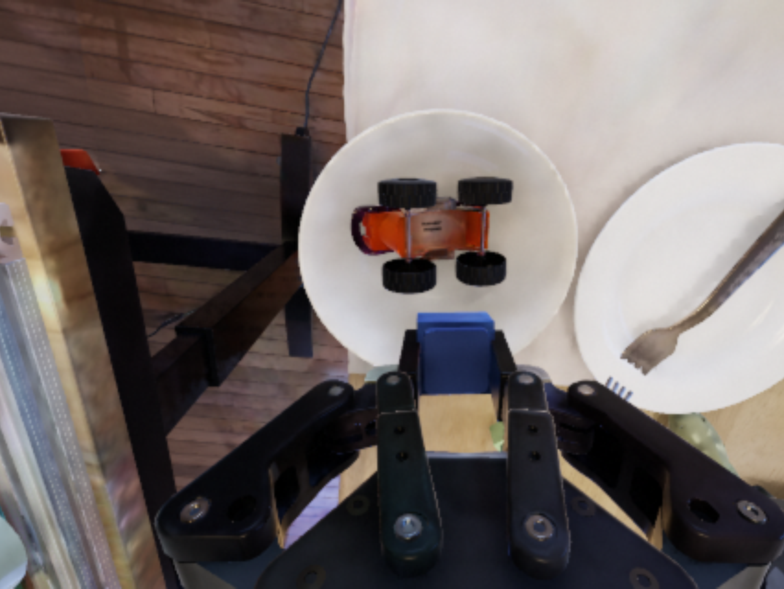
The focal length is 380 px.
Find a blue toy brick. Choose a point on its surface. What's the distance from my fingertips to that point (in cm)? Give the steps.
Where the fingertips would meet: pixel (454, 348), depth ≈ 17.4 cm
Blue toy brick: pixel (446, 369), depth ≈ 15.5 cm
Ahead = object depth - fingertip depth = 15.5 - 17.4 = -1.9 cm
Right of the fingertips ≈ -0.4 cm
Down from the fingertips ≈ 0.6 cm
Total distance = √(ahead² + right² + down²) = √((-1.9)² + (-0.4)² + 0.6²) = 2.0 cm
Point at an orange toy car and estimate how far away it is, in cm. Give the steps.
Position in the image: (426, 218)
Edges: (353, 237), (487, 234)
Size in the image = √((487 - 353)² + (237 - 234)²) = 134 px
Actual size ≈ 7.2 cm
Depth = focal length × actual size / size in the image = 380 × 7.2 / 134 = 20.4 cm
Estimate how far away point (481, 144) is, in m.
0.18
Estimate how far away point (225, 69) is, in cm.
97.0
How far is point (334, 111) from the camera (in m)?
1.02
